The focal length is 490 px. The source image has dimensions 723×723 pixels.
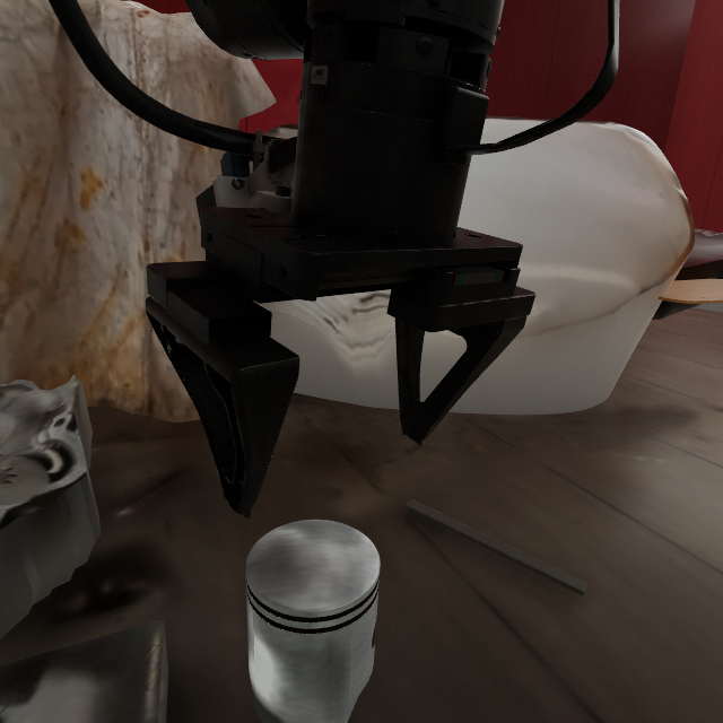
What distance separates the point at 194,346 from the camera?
13.2cm

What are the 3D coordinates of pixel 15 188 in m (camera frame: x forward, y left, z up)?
(0.430, 0.307, 0.154)

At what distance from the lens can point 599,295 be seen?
0.487 meters

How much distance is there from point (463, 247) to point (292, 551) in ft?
0.531

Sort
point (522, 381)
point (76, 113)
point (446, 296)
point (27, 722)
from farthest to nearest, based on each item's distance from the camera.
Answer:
1. point (522, 381)
2. point (76, 113)
3. point (27, 722)
4. point (446, 296)

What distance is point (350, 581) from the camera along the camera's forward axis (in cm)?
21.8

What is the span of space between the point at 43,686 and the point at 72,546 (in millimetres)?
102

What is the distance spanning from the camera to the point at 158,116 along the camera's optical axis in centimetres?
20.3

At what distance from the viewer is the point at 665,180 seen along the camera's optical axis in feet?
1.643

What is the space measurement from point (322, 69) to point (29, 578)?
0.297m

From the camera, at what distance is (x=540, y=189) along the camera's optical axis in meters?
0.480

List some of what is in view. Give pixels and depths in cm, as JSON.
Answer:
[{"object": "silver piston", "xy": [297, 676], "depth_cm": 21.4}, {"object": "thin grey bar", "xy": [482, 540], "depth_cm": 35.3}]

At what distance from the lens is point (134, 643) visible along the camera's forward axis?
0.234m

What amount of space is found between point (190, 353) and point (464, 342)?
38.3 centimetres

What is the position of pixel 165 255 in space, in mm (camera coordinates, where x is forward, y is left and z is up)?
(479, 194, 104)

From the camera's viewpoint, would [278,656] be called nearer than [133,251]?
Yes

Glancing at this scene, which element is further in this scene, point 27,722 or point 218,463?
point 27,722

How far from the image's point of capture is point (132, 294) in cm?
48.1
